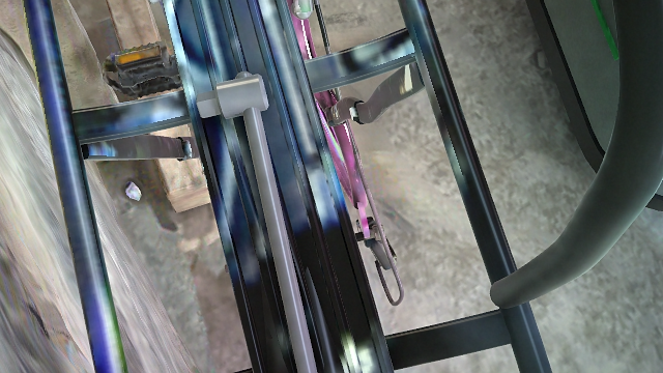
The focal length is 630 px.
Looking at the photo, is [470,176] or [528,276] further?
[470,176]

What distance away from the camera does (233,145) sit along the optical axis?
0.713ft

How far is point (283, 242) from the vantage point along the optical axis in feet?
0.663

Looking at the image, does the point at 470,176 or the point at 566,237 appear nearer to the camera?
the point at 566,237

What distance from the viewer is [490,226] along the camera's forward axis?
0.207 m

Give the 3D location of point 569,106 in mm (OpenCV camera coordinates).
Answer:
(395, -133, 1050)

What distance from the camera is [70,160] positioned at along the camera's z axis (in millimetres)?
216

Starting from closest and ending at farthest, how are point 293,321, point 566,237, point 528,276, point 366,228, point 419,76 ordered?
point 566,237
point 528,276
point 293,321
point 419,76
point 366,228

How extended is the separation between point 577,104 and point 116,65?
713 millimetres

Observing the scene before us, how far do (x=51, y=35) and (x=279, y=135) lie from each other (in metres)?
0.091

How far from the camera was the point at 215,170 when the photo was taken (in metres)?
0.217

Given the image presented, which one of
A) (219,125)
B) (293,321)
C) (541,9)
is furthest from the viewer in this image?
(541,9)

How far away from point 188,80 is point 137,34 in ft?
2.662

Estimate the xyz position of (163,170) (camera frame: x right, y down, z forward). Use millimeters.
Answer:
(-242, -23, 908)

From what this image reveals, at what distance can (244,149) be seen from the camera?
21.9 centimetres

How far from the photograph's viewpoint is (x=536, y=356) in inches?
7.76

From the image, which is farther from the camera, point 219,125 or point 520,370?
point 219,125

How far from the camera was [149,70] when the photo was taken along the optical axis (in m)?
0.750

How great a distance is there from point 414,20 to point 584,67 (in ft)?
2.831

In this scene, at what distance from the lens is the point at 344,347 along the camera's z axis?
0.662 feet

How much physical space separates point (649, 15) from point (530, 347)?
13.4 cm

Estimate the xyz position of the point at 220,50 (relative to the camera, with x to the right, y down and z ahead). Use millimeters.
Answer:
(-40, -49, 227)

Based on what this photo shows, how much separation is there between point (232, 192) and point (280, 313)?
0.145ft
